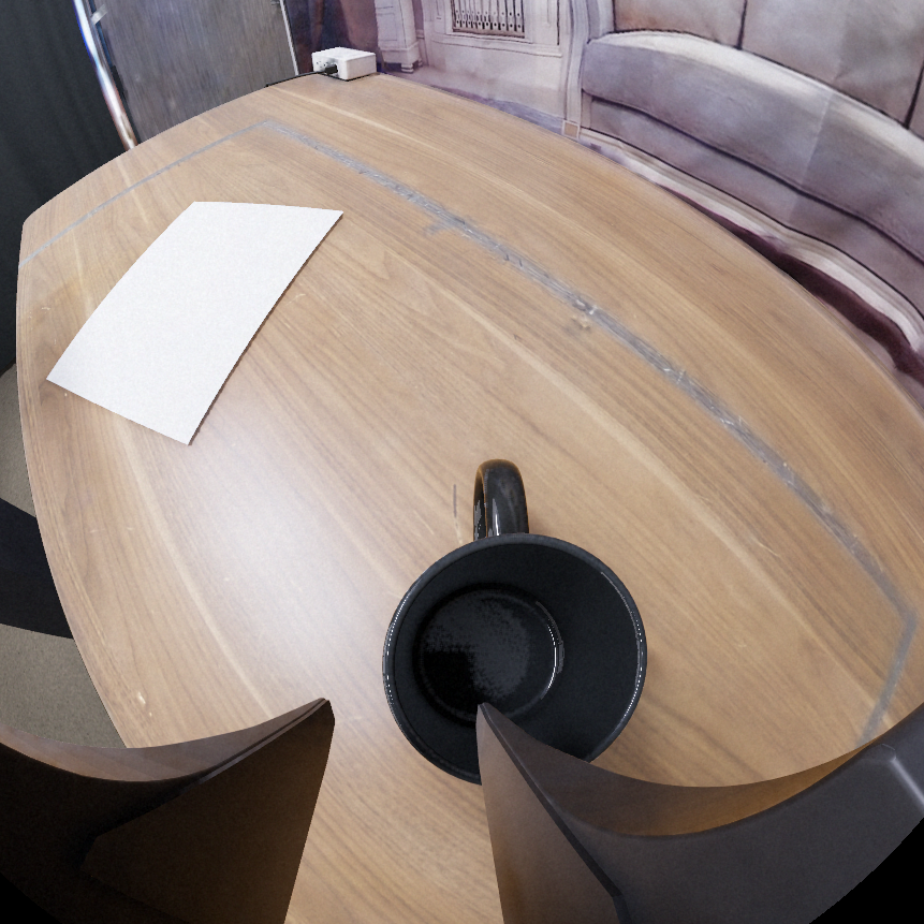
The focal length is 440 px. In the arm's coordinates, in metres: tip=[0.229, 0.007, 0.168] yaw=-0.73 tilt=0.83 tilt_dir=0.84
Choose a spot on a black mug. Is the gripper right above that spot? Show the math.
Black mug: at (457, 626)
Where the gripper would land: (420, 680)
Error right in the image: about 0.020 m
Error up in the image: about 0.030 m
Image right, in the arm's axes = (cos(yaw), sin(yaw)) = (cos(-0.73), sin(-0.73)) = (0.745, -0.667)
Image up, in the arm's axes = (-sin(yaw), cos(yaw)) = (0.667, 0.745)
Move = error right * image right + error up * image up = 0.020 * (0.745, -0.667) + 0.030 * (0.667, 0.745) = (0.035, 0.009) m
New position = tip + move = (0.229, 0.007) + (0.035, 0.009) = (0.264, 0.016) m
Distance to move = sqrt(0.035^2 + 0.009^2) = 0.036 m
Lined up (within 0.02 m)? 0.036 >= 0.02, so no
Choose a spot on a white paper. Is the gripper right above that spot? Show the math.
White paper: at (180, 360)
Where the gripper would land: (420, 680)
Error right in the image: about -0.201 m
Error up in the image: about 0.217 m
Image right, in the arm's axes = (cos(yaw), sin(yaw)) = (cos(-0.73), sin(-0.73)) = (0.745, -0.667)
Image up, in the arm's axes = (-sin(yaw), cos(yaw)) = (0.667, 0.745)
Move = error right * image right + error up * image up = -0.201 * (0.745, -0.667) + 0.217 * (0.667, 0.745) = (-0.005, 0.296) m
New position = tip + move = (0.229, 0.007) + (-0.005, 0.296) = (0.224, 0.303) m
Distance to move = sqrt((-0.005)^2 + 0.296^2) = 0.296 m
Lined up (within 0.02 m)? 0.296 >= 0.02, so no
